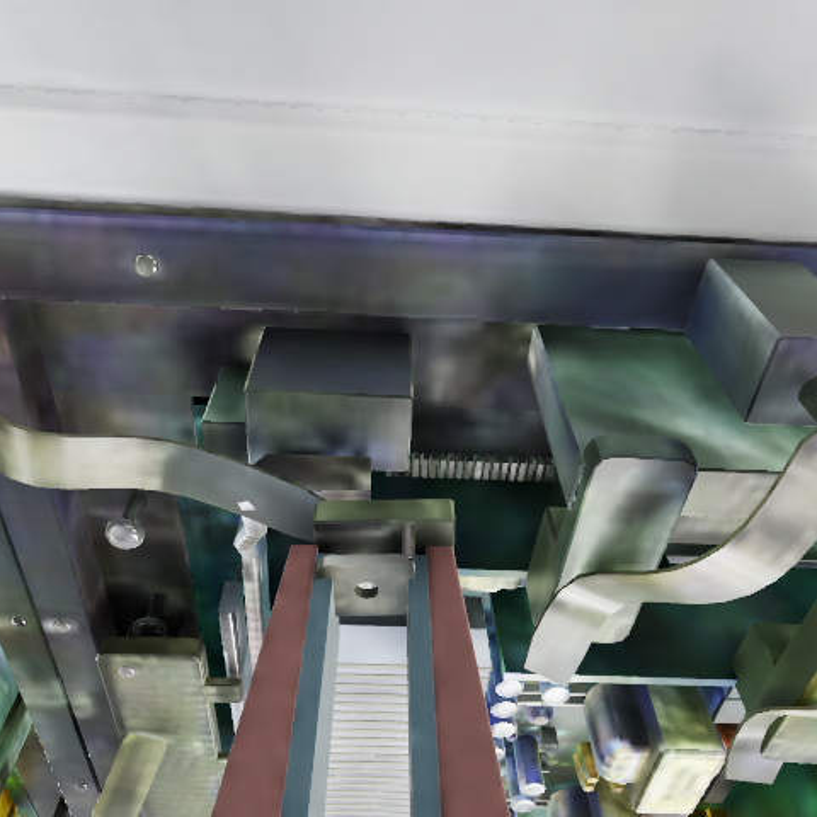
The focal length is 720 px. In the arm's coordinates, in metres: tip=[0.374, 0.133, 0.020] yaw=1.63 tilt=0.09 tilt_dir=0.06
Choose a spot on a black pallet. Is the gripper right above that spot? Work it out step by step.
Black pallet: pixel (26, 346)
Spot straight below the gripper: (378, 418)
Offset right in the image ≈ -0.071 m
Offset up in the image ≈ 0.022 m
Image right, in the arm's axes = (cos(yaw), sin(yaw)) = (cos(1.63), sin(1.63)) = (-0.059, 0.998)
Image up, in the arm's axes = (-sin(yaw), cos(yaw)) = (-0.998, -0.059)
Move = offset right × image right + offset up × image up = -0.071 × (-0.059, 0.998) + 0.022 × (-0.998, -0.059) = (-0.018, -0.072) m
New position = tip + move = (0.374, 0.133) + (-0.018, -0.072) = (0.356, 0.061) m
Distance to move = √((-0.018)² + (-0.072)²) = 0.074 m
Lined up (within 0.02 m)? 0.074 ≥ 0.02, so no
